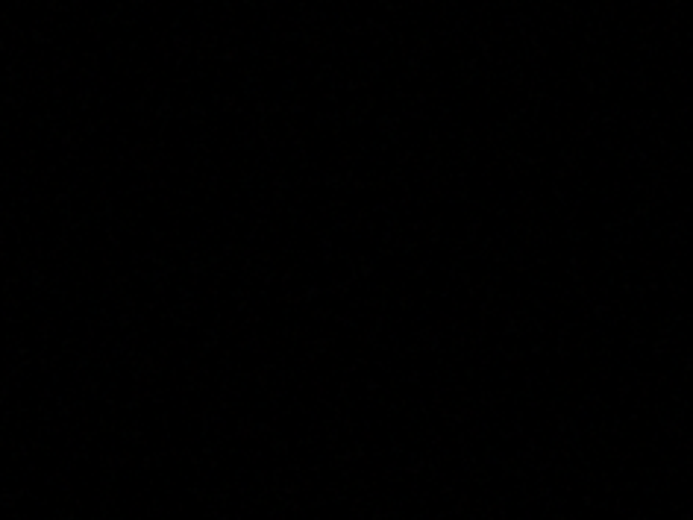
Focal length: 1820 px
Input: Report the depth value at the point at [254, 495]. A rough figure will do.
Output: 1.5m
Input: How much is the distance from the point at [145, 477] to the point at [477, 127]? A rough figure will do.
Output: 0.5m
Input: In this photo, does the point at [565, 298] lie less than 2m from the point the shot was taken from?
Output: yes
